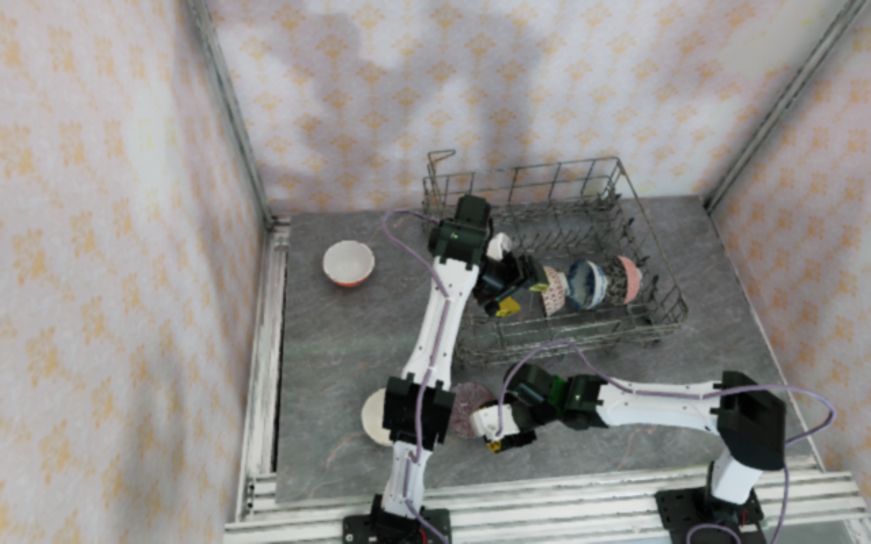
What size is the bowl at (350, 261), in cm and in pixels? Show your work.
Physical span ≈ 11.8 cm
Edge pixels: (322, 263), (374, 263)
Span in pixels = 374 - 322 = 52 px
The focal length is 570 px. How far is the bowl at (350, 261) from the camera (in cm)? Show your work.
Distance = focal length × physical span / span in pixels = 570 × 11.8 / 52 = 129.3 cm
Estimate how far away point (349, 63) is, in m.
1.109
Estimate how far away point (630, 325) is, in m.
1.263
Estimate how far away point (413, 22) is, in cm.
104.7
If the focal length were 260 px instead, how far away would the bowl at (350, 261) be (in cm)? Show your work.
Distance = focal length × physical span / span in pixels = 260 × 11.8 / 52 = 59.0 cm
